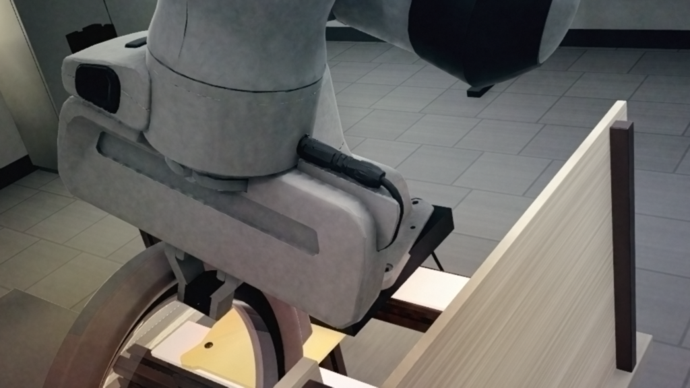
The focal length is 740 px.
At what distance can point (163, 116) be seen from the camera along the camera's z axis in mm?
350

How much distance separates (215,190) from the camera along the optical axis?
0.393 meters

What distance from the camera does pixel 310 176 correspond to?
0.374 meters

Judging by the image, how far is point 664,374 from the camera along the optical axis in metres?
1.884

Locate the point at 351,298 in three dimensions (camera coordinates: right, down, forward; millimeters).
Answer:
(3, 53, 378)

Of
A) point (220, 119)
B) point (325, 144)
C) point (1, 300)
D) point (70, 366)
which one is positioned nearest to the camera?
point (220, 119)

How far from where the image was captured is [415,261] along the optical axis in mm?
789

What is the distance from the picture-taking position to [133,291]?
1.406 feet

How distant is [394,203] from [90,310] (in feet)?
0.616

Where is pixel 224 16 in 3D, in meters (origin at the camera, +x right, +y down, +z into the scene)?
(-0.051, -0.076, 0.318)

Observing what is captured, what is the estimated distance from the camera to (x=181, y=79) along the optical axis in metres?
0.335

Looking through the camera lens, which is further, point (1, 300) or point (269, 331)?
point (1, 300)

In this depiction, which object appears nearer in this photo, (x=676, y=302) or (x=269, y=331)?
(x=269, y=331)

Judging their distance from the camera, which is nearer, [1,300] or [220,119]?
[220,119]

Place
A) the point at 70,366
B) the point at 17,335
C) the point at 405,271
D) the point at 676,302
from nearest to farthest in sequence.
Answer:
the point at 70,366, the point at 405,271, the point at 17,335, the point at 676,302

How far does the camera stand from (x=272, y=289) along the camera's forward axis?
15.73 inches

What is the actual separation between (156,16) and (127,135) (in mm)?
72

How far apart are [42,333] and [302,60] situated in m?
1.076

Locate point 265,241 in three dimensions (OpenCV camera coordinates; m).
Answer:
(-0.041, 0.025, 0.388)

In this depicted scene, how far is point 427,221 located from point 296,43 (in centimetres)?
50.7

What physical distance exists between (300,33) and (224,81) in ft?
0.133

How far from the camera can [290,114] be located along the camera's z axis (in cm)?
35.2

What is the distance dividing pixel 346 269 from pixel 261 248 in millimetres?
49
